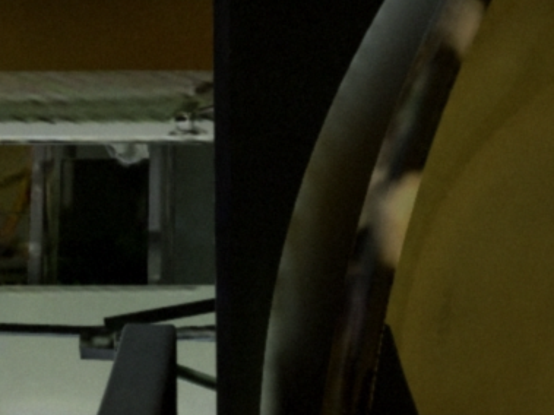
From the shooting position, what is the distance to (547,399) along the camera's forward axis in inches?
8.72

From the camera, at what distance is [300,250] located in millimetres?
133

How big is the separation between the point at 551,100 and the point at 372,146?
0.097 meters

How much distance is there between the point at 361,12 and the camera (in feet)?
1.918

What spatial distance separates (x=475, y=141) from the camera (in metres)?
0.201

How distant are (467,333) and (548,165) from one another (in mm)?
33

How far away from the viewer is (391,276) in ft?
0.391

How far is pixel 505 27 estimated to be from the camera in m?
0.191

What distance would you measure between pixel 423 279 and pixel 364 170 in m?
0.079

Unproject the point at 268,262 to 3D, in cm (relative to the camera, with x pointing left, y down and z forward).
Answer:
(0.4, 2.7, 60.8)

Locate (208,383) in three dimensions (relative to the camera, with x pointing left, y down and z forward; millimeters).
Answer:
(113, 290, 2013)

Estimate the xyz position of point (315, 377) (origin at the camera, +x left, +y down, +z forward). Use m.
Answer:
(-0.004, 0.017, 0.122)

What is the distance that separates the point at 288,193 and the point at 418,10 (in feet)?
1.554

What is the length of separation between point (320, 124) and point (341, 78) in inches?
0.96

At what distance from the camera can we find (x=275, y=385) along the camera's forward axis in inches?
5.26

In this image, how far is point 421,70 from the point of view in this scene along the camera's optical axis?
12.1 centimetres

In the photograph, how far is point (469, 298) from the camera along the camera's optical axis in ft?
0.676
